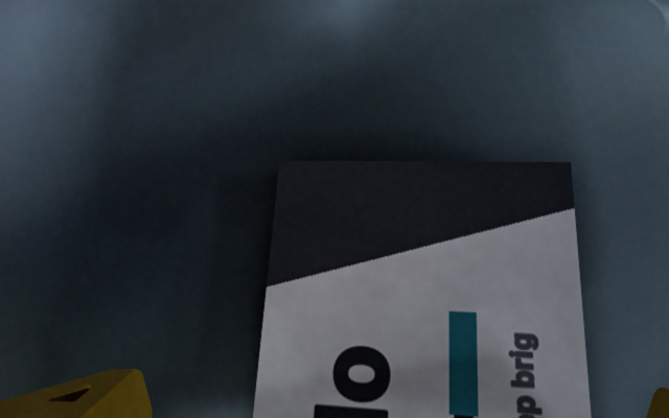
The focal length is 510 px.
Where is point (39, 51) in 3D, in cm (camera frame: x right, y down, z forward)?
(-10.9, -5.8, 18.8)

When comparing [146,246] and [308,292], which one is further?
[146,246]

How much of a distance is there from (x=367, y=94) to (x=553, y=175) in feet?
0.212

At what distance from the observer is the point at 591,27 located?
15.9 centimetres

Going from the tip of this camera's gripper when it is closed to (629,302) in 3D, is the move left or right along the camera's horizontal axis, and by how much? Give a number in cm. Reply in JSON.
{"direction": "right", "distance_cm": 6.7}

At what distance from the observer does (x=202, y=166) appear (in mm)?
163

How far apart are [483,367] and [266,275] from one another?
0.218 ft

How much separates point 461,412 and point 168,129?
0.124 meters

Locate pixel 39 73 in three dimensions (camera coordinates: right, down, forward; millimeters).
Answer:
(-107, -49, 184)

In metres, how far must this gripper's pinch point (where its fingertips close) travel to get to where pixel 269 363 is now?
0.037

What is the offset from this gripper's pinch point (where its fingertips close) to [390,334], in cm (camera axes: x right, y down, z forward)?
(0.3, -0.4, 2.5)

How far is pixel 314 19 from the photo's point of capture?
0.574 feet

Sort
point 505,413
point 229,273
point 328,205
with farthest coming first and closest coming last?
point 229,273
point 328,205
point 505,413

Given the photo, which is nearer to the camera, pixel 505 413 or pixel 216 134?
pixel 505 413

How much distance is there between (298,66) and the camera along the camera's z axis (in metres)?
0.170

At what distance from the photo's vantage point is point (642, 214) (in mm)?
140

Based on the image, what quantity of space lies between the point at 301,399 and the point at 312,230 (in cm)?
4.0

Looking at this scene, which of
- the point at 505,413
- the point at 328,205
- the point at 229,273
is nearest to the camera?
the point at 505,413

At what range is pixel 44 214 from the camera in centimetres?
16.6

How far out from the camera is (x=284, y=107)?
16.6 cm

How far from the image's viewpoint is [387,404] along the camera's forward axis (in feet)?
0.371

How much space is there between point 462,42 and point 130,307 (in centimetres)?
13.3

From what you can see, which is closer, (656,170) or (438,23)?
(656,170)

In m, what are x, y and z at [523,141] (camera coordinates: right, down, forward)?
(0.056, -0.020, 0.151)

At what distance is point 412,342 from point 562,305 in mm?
35

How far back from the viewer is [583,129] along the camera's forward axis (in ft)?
0.491
